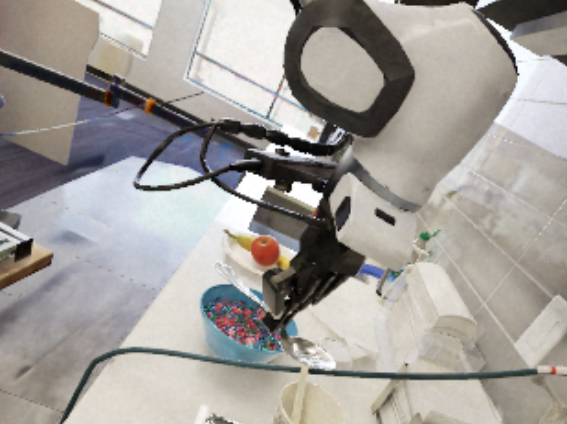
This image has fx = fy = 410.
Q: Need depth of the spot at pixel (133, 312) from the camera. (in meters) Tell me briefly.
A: Depth: 1.983 meters.
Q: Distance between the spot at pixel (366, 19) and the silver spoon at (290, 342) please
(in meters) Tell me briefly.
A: approx 0.334 meters
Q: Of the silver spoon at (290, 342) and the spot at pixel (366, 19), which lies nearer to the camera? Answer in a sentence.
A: The spot at pixel (366, 19) is closer.
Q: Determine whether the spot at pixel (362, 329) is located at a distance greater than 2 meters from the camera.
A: nope
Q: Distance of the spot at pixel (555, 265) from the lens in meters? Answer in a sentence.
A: I'd estimate 0.690 meters.
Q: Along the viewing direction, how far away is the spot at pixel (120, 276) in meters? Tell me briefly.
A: 2.221 meters, roughly.
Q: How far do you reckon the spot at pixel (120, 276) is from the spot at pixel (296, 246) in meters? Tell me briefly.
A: About 1.075 meters.
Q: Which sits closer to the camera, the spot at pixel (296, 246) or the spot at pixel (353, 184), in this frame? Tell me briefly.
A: Should be the spot at pixel (353, 184).
